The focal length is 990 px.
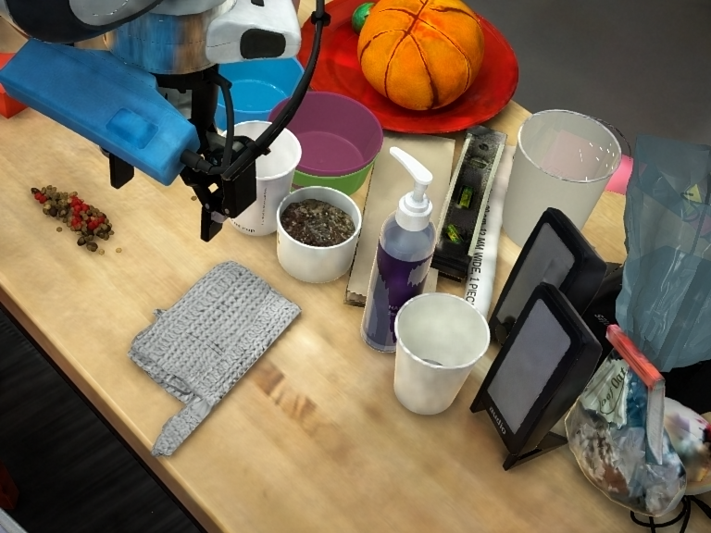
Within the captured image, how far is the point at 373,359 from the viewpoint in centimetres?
89.9

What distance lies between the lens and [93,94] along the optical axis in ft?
2.031

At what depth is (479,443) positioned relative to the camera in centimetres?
85.5

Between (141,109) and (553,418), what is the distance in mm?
414

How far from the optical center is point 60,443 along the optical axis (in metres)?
1.886

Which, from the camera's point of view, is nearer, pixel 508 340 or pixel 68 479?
pixel 508 340

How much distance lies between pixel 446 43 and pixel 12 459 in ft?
4.075

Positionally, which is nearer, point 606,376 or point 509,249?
point 606,376

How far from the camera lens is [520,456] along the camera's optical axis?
82.9cm

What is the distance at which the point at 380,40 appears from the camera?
1062 mm

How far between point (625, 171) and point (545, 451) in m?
0.384

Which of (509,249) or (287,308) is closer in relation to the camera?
(287,308)

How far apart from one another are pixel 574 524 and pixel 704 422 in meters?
0.140

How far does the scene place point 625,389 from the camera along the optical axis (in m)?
0.788

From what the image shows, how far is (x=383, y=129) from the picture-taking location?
108.5 cm

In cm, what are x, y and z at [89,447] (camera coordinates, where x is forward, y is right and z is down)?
(188.9, -50.7, 34.5)

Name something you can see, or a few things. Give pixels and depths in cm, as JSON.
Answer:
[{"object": "white paper cup", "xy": [448, 338], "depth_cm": 87.4}, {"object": "spirit level", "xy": [453, 223], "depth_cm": 99.2}, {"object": "large cup", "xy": [571, 174], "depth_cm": 101.5}, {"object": "black framed panel", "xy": [559, 339], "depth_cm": 74.2}, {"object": "small white bowl", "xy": [314, 266], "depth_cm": 92.6}, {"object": "orange pumpkin", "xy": [407, 53], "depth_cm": 104.7}]

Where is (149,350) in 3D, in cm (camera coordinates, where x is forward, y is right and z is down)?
(86.9, -18.0, 7.3)
